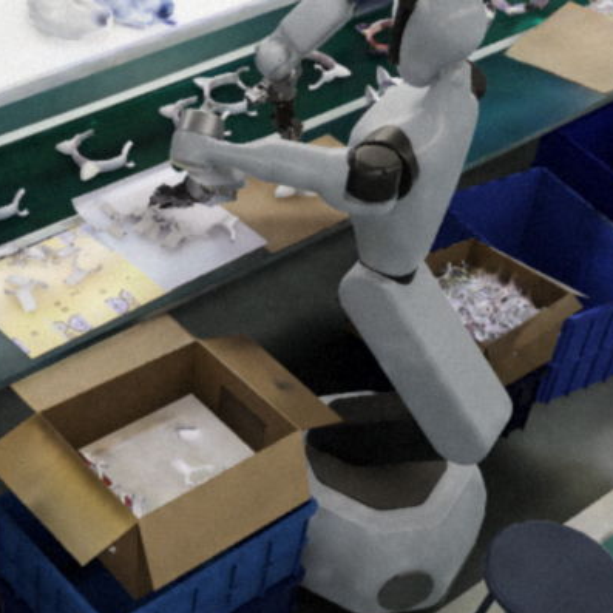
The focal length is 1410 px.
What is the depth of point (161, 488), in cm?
294.0
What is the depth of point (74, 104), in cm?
371.1
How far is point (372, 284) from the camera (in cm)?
300.0
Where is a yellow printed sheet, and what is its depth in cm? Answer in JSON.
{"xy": [107, 287], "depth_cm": 315.0}
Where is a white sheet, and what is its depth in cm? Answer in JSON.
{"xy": [184, 267], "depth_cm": 322.0}
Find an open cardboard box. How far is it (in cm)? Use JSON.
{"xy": [235, 409], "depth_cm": 305.0}
